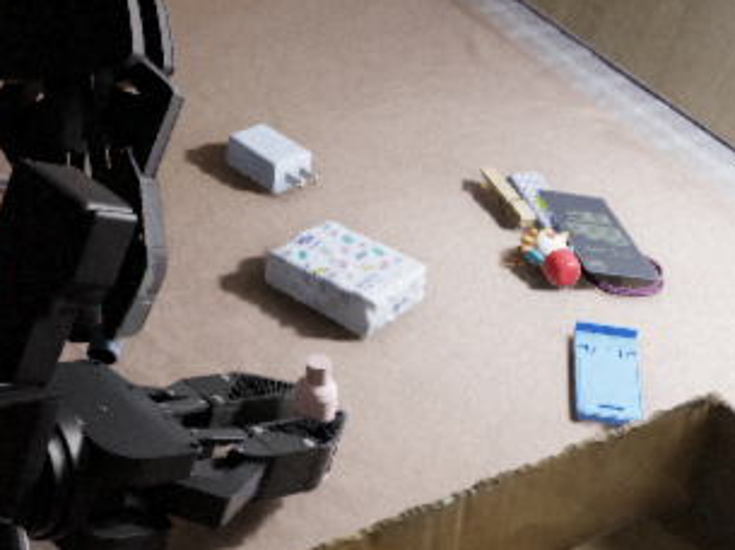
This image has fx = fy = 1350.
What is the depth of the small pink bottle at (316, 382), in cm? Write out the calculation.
Real span ~ 3.1 cm
Edges: (312, 419), (320, 355)
Span in pixels = sqrt((320 - 312)**2 + (419 - 355)**2) = 64 px
Depth = focal length * real span / span in pixels = 1350 * 3.1 / 64 = 65.4 cm
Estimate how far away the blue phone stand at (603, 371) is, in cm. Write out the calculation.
Real span ~ 3.8 cm
Edges: (574, 373), (638, 369)
Span in pixels = sqrt((638 - 574)**2 + (373 - 369)**2) = 64 px
Depth = focal length * real span / span in pixels = 1350 * 3.8 / 64 = 80.2 cm
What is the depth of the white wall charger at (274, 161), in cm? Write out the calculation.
Real span ~ 5.8 cm
Edges: (233, 134), (305, 182)
Span in pixels = sqrt((305 - 233)**2 + (182 - 134)**2) = 87 px
Depth = focal length * real span / span in pixels = 1350 * 5.8 / 87 = 90.0 cm
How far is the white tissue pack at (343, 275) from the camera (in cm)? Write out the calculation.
Real span ~ 8.2 cm
Edges: (284, 246), (409, 308)
Span in pixels = sqrt((409 - 284)**2 + (308 - 246)**2) = 140 px
Depth = focal length * real span / span in pixels = 1350 * 8.2 / 140 = 79.1 cm
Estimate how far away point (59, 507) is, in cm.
52.1
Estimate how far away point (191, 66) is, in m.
1.029
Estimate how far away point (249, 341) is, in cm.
76.1
